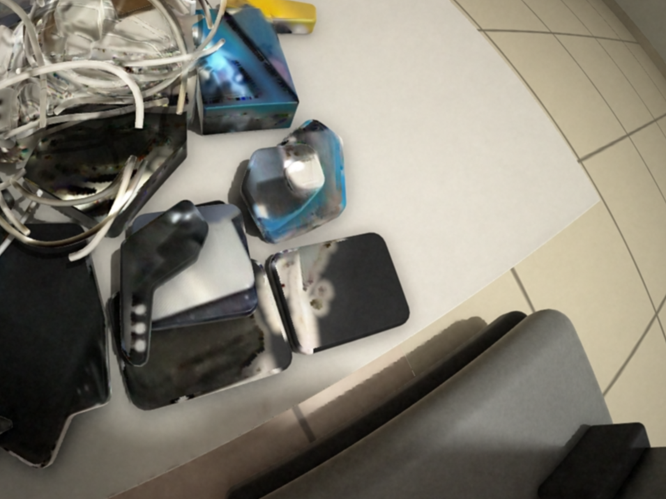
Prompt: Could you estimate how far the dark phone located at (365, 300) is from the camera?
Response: 0.234 metres.

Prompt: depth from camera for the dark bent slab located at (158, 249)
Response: 0.189 metres.

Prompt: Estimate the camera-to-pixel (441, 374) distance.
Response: 0.468 metres.

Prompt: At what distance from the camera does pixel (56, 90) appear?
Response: 0.189 metres.

